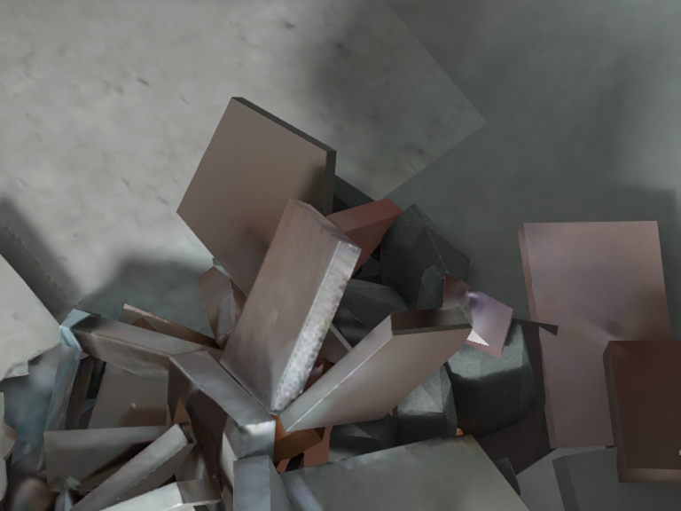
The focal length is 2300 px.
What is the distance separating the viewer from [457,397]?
1615 millimetres

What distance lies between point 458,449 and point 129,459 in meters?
0.241

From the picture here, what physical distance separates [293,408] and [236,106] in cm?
24.0

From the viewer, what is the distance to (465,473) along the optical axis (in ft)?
5.010

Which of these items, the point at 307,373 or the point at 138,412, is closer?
the point at 307,373

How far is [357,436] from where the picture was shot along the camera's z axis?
61.02 inches

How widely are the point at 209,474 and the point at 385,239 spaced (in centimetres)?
23.1

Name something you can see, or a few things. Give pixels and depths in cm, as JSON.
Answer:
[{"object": "grey stone slab", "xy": [299, 280], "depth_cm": 152.5}]

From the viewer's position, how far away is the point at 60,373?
1710 mm

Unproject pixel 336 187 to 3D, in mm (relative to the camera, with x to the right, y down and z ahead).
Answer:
(-3, -50, 1680)

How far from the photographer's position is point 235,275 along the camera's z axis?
1629mm

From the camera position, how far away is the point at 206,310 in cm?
165.5

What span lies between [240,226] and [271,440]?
183 millimetres

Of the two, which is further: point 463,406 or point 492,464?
point 463,406

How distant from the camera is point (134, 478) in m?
1.557

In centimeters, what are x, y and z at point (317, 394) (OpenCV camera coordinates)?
(-1.5, 9.0, 149.8)

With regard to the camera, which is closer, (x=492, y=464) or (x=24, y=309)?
(x=492, y=464)

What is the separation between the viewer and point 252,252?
5.323ft
